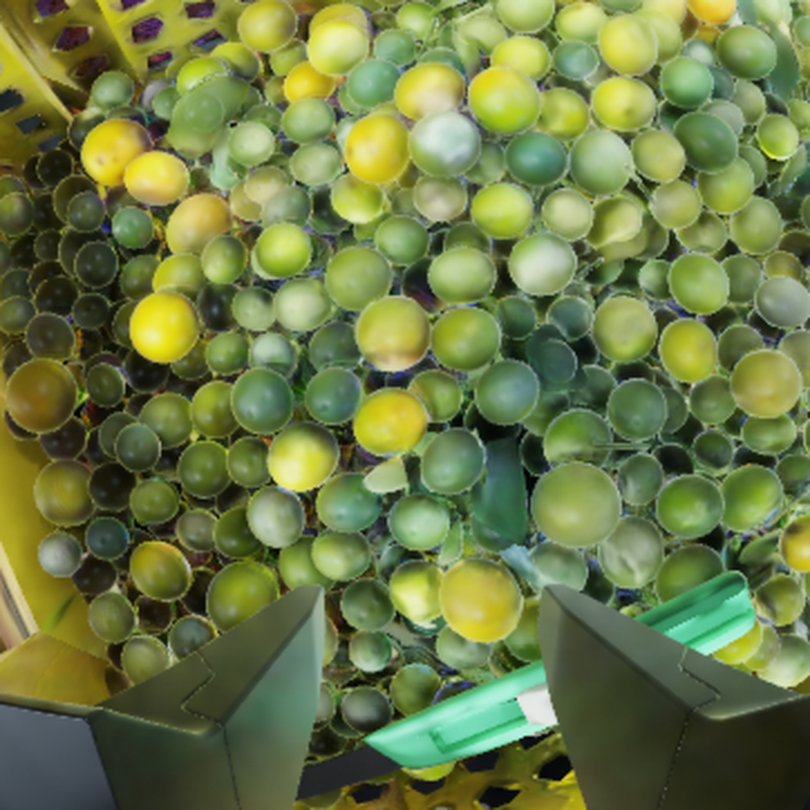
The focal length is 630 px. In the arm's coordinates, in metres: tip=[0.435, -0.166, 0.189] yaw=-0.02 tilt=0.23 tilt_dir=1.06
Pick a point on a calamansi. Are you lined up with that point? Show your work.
Calamansi: at (576, 491)
Where the gripper would land: (375, 507)
Offset right in the picture ~ 0.055 m
Offset up in the picture ~ 0.013 m
Picture right, in the arm's axes = (cos(yaw), sin(yaw)) = (cos(-0.02), sin(-0.02)) = (1.000, -0.020)
Picture up, in the arm's axes = (-sin(yaw), cos(yaw)) = (0.020, 1.000)
Move = offset right * picture right + offset up * picture up = 0.055 * (1.000, -0.020) + 0.013 * (0.020, 1.000) = (0.055, 0.012) m
Target = tip + move = (0.435, -0.166) + (0.055, 0.012) = (0.490, -0.154) m
Distance to move = sqrt(0.055**2 + 0.012**2) = 0.056 m
Lined up (within 0.02 m)? 0.056 >= 0.02, so no
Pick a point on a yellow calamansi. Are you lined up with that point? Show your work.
Yellow calamansi: at (168, 312)
Where the gripper would land: (375, 507)
Offset right in the picture ~ -0.076 m
Offset up in the picture ~ 0.070 m
Picture right, in the arm's axes = (cos(yaw), sin(yaw)) = (cos(-0.02), sin(-0.02)) = (1.000, -0.020)
Picture up, in the arm's axes = (-sin(yaw), cos(yaw)) = (0.020, 1.000)
Move = offset right * picture right + offset up * picture up = -0.076 * (1.000, -0.020) + 0.070 * (0.020, 1.000) = (-0.075, 0.072) m
Target = tip + move = (0.435, -0.166) + (-0.075, 0.072) = (0.360, -0.094) m
Distance to move = sqrt((-0.075)**2 + 0.072**2) = 0.104 m
Lined up (within 0.02 m)? 0.104 >= 0.02, so no
